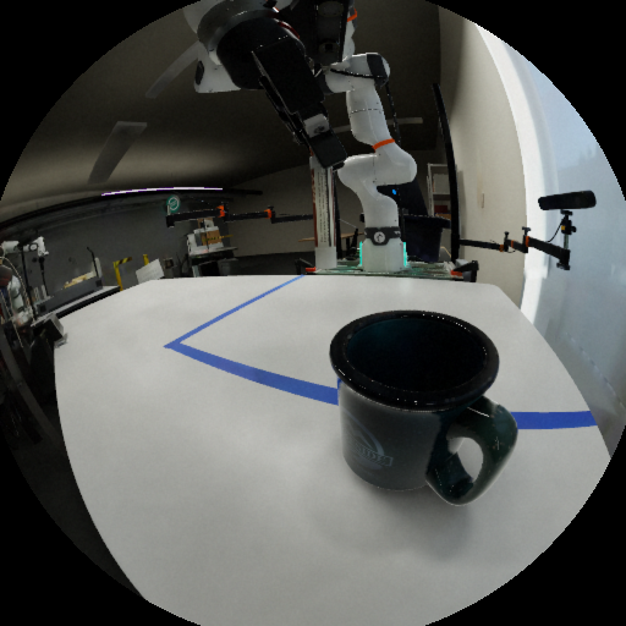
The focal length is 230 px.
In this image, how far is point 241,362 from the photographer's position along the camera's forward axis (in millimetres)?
295

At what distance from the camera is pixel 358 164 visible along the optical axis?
58.2 centimetres

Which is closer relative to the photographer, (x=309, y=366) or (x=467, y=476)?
(x=467, y=476)

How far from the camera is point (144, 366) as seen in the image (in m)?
0.294

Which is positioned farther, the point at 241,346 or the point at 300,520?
the point at 241,346

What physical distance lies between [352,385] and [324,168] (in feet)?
0.498

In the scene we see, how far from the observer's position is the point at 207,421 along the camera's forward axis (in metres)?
0.194

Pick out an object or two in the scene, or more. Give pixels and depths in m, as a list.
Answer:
- dark mug (440,386): 0.159 m
- dark tub (433,223): 0.756 m

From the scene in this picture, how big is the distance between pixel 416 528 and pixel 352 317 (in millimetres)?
340

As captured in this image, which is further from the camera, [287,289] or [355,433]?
[287,289]

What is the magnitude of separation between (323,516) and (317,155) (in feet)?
0.822

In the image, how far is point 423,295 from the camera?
474 millimetres

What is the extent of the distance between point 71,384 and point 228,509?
39.2 cm

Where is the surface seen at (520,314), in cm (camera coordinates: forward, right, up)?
(32.1, 40.9, -0.4)

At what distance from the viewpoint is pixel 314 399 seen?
219mm

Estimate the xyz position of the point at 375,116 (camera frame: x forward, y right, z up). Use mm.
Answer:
(471, 181, 565)

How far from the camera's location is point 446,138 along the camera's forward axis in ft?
1.979

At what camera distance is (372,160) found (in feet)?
1.849
